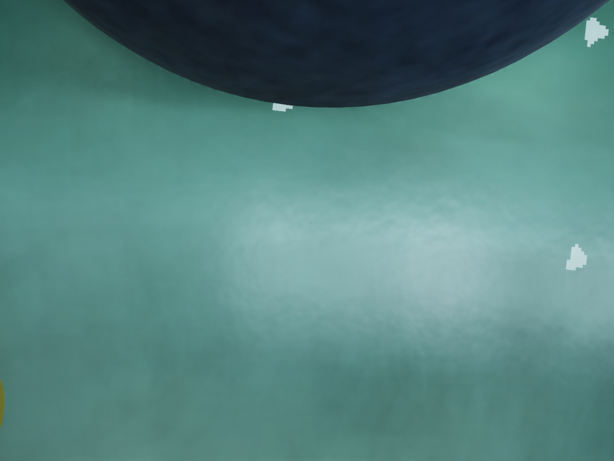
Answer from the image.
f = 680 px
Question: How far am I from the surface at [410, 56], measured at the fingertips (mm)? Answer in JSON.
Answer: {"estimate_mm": 42}

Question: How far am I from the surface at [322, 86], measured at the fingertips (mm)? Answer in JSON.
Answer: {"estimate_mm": 39}

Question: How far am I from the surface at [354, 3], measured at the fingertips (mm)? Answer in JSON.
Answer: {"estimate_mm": 45}

